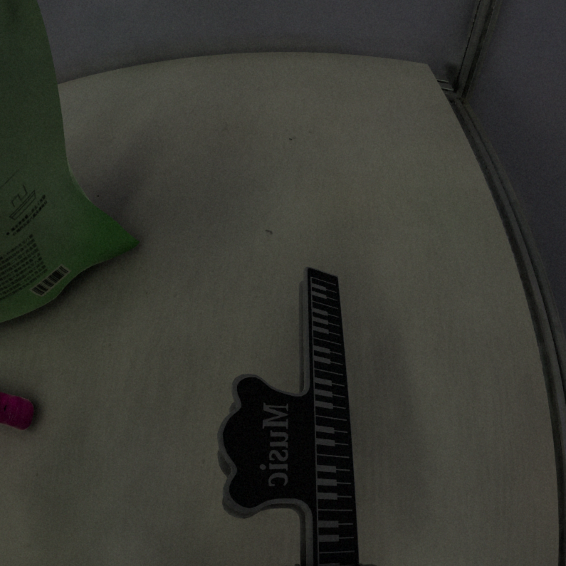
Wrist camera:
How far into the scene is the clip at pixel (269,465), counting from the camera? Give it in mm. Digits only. 91
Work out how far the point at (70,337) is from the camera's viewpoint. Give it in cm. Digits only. 24.3
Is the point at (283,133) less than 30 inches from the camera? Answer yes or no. Yes.
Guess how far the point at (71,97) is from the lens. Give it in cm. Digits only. 47.4
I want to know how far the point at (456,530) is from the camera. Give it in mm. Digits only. 161
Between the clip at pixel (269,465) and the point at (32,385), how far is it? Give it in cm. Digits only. 23.2
